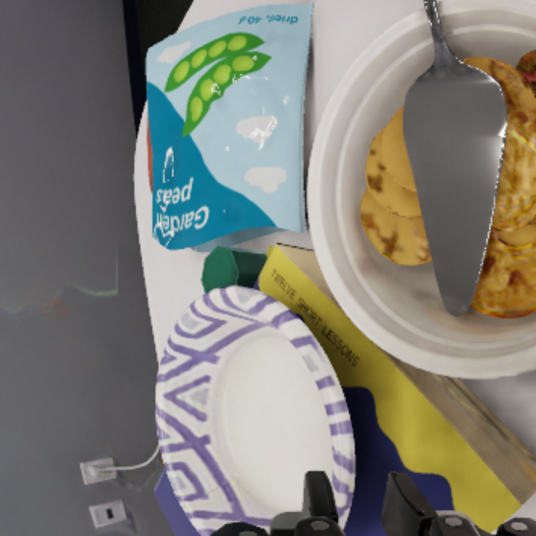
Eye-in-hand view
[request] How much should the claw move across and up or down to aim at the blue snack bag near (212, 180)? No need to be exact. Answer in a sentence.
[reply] Move the gripper 7 cm left and 14 cm up.
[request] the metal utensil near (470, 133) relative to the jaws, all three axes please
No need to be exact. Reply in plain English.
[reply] 5 cm right, 14 cm up and 3 cm forward to reach the metal utensil.
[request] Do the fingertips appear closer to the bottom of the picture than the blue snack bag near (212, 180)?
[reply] Yes.
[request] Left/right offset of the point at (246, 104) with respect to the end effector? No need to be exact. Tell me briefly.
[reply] 4 cm left, approximately.
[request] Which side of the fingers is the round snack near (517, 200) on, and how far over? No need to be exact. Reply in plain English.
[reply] 7 cm right to line up with the round snack near (517, 200).
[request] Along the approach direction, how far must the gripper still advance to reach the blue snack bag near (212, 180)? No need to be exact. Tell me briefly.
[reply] Roughly 17 cm ahead of the tips.
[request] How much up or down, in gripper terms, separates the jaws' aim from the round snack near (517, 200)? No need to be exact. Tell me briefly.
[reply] Roughly 11 cm up.
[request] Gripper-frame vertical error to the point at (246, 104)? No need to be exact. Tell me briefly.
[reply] 19 cm up in the tool frame.
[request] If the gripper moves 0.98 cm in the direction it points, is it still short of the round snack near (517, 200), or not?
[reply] Yes
